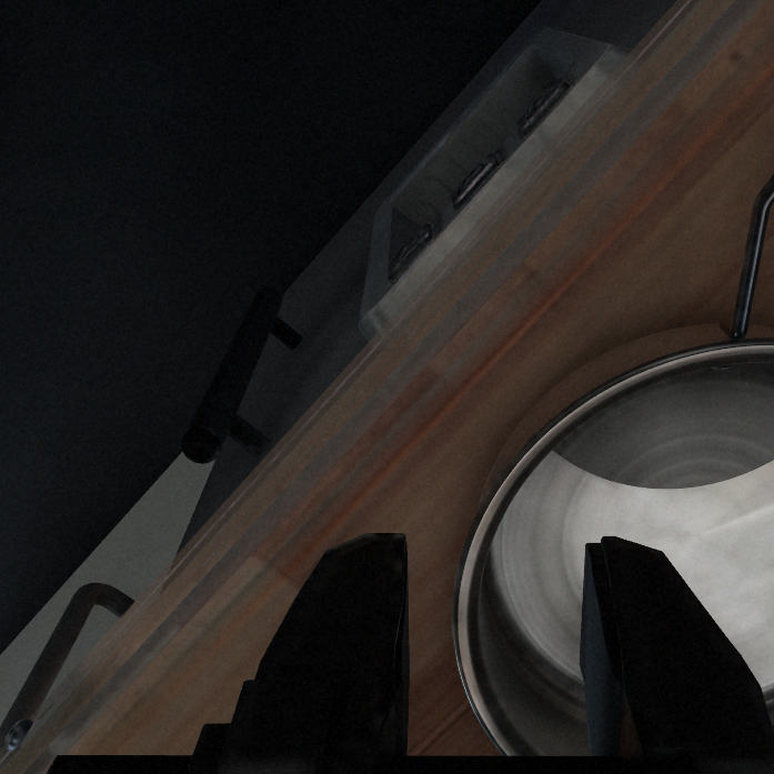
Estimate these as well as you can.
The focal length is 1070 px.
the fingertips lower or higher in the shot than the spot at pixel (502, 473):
lower
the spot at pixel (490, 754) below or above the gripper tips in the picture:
below
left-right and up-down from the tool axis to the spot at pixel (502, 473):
0.1 centimetres right; 1.0 centimetres up
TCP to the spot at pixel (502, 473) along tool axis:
2.1 centimetres
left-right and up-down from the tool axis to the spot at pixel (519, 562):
0.5 centimetres right; 2.3 centimetres down
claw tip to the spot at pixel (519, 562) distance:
5.2 centimetres
